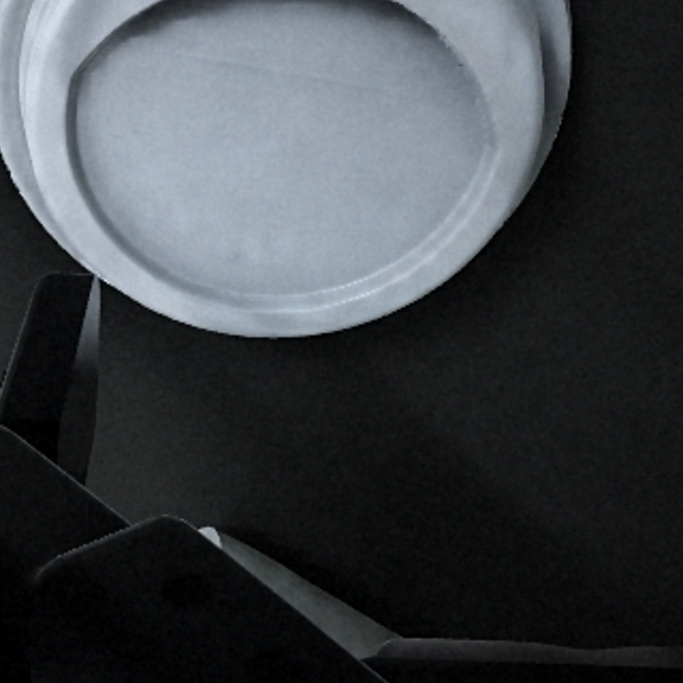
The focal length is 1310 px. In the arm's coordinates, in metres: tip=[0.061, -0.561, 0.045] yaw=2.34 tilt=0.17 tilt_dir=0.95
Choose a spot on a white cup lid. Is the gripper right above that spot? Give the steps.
White cup lid: at (184, 86)
Spot straight below the gripper: (399, 185)
Error right in the picture ~ -0.033 m
Error up in the picture ~ 0.015 m
Picture right, in the arm's axes = (cos(yaw), sin(yaw)) = (cos(2.34), sin(2.34)) = (-0.696, 0.718)
Picture up, in the arm's axes = (-sin(yaw), cos(yaw)) = (-0.718, -0.696)
Move = error right * picture right + error up * picture up = -0.033 * (-0.696, 0.718) + 0.015 * (-0.718, -0.696) = (0.012, -0.034) m
New position = tip + move = (0.061, -0.561) + (0.012, -0.034) = (0.073, -0.595) m
Distance to move = sqrt(0.012**2 + (-0.034)**2) = 0.036 m
Lined up (within 0.02 m)? 0.036 >= 0.02, so no
